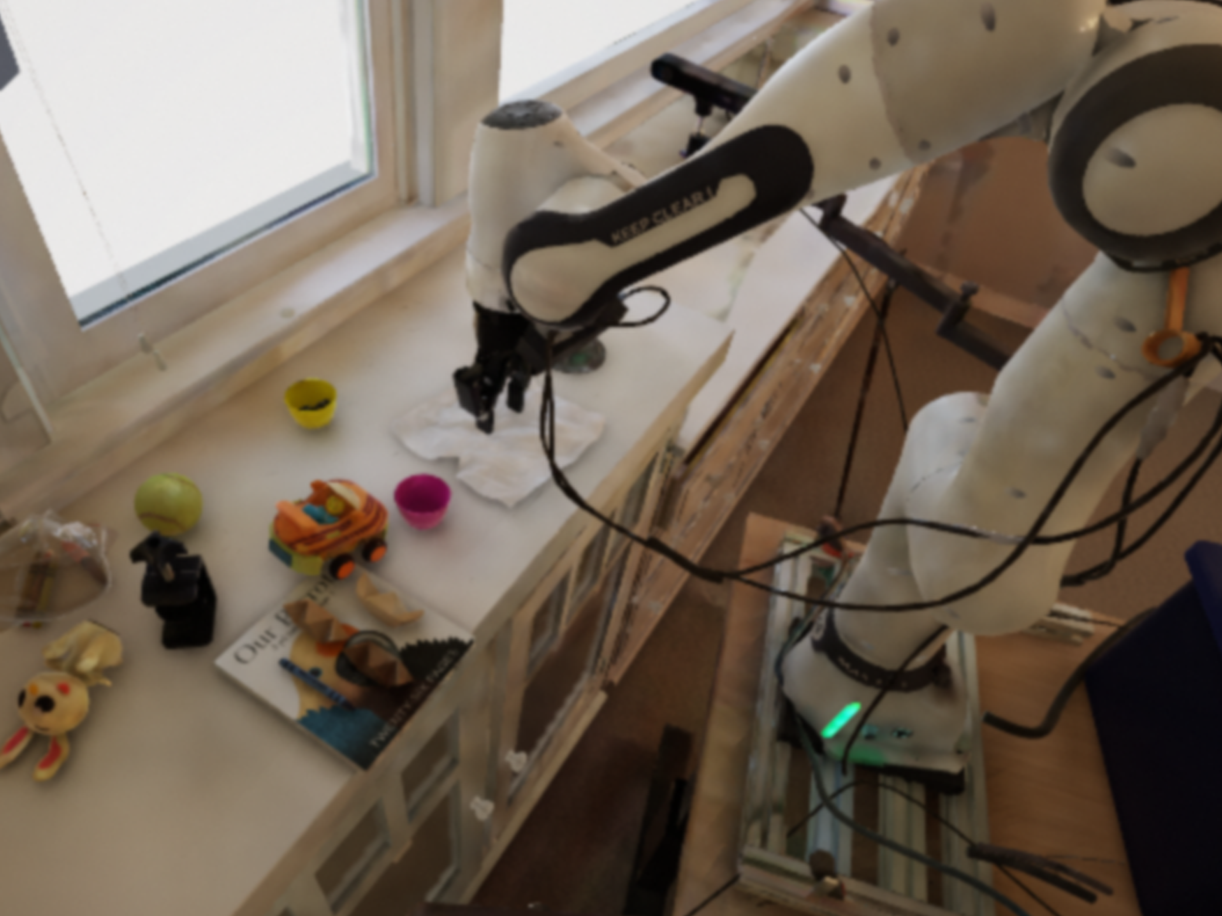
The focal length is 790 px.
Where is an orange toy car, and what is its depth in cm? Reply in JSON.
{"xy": [360, 513], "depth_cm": 77.6}
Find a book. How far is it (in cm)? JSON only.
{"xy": [348, 736], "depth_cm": 68.0}
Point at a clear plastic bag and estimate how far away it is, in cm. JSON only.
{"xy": [70, 569], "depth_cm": 71.5}
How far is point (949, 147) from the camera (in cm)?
52.3
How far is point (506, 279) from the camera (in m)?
0.647
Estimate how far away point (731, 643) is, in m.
1.058
